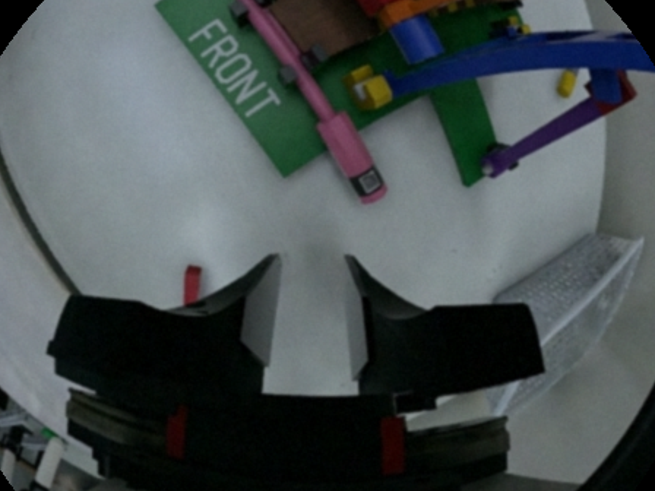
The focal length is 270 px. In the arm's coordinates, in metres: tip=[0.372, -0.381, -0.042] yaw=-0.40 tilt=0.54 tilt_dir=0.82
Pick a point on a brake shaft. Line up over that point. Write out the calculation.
Brake shaft: pixel (345, 138)
Going straight down, the gripper lands at: (297, 215)
Offset right in the picture ≈ 0.026 m
Offset up in the picture ≈ 0.058 m
Picture right, in the arm's axes = (cos(yaw), sin(yaw)) = (cos(-0.40), sin(-0.40)) = (0.921, -0.389)
Picture up, in the arm's axes = (-sin(yaw), cos(yaw)) = (0.389, 0.921)
Move = offset right * picture right + offset up * picture up = 0.026 * (0.921, -0.389) + 0.058 * (0.389, 0.921) = (0.047, 0.043) m
Goal = tip + move = (0.372, -0.381) + (0.047, 0.043) = (0.419, -0.338) m
Length of the move = sqrt(0.047^2 + 0.043^2) = 0.064 m
Lined up to begin with (within 0.02 m)? 0.064 >= 0.02, so no
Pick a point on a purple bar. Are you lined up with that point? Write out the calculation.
Purple bar: pixel (499, 161)
Going straight down, the gripper lands at: (297, 215)
Offset right in the picture ≈ 0.148 m
Offset up in the picture ≈ 0.053 m
Picture right, in the arm's axes = (cos(yaw), sin(yaw)) = (cos(-0.40), sin(-0.40)) = (0.921, -0.389)
Picture up, in the arm's axes = (-sin(yaw), cos(yaw)) = (0.389, 0.921)
Move = offset right * picture right + offset up * picture up = 0.148 * (0.921, -0.389) + 0.053 * (0.389, 0.921) = (0.157, -0.009) m
Goal = tip + move = (0.372, -0.381) + (0.157, -0.009) = (0.529, -0.390) m
Length of the move = sqrt(0.157^2 + (-0.009)^2) = 0.157 m
Lined up (within 0.02 m)? 0.157 >= 0.02, so no
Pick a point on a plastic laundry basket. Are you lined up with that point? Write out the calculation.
Plastic laundry basket: pixel (540, 290)
Going straight down, the gripper lands at: (297, 215)
Offset right in the picture ≈ 0.284 m
Offset up in the picture ≈ -0.086 m
Picture right, in the arm's axes = (cos(yaw), sin(yaw)) = (cos(-0.40), sin(-0.40)) = (0.921, -0.389)
Picture up, in the arm's axes = (-sin(yaw), cos(yaw)) = (0.389, 0.921)
Move = offset right * picture right + offset up * picture up = 0.284 * (0.921, -0.389) + (-0.086) * (0.389, 0.921) = (0.228, -0.190) m
Goal = tip + move = (0.372, -0.381) + (0.228, -0.190) = (0.600, -0.571) m
Length of the move = sqrt(0.228^2 + (-0.190)^2) = 0.297 m
Lined up (within 0.02 m)? 0.297 >= 0.02, so no
